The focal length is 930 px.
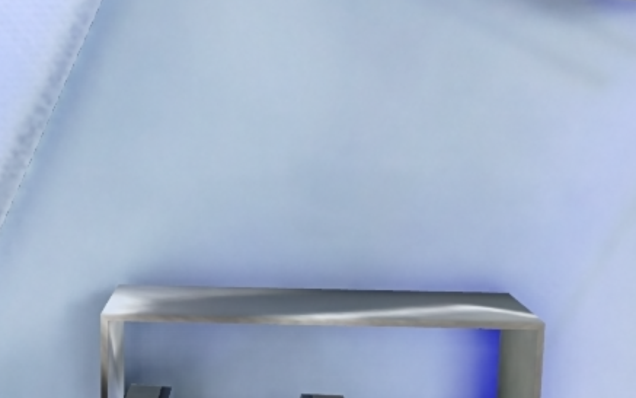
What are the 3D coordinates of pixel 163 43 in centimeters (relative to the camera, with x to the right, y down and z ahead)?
(-3.2, -3.3, 19.3)

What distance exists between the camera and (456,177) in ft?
0.66

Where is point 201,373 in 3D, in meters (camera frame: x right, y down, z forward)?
(-0.026, 0.038, 0.204)

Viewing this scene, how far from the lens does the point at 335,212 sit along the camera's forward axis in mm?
201

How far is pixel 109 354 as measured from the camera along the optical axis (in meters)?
0.18

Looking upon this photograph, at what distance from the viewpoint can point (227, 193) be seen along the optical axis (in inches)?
7.82

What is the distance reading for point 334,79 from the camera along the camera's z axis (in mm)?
197

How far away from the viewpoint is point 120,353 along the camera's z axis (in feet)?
0.64

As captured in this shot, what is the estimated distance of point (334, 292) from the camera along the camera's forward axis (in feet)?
0.65

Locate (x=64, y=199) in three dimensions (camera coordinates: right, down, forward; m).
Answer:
(-0.054, 0.000, 0.196)

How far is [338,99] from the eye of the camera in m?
0.20

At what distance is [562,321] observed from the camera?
0.682 ft
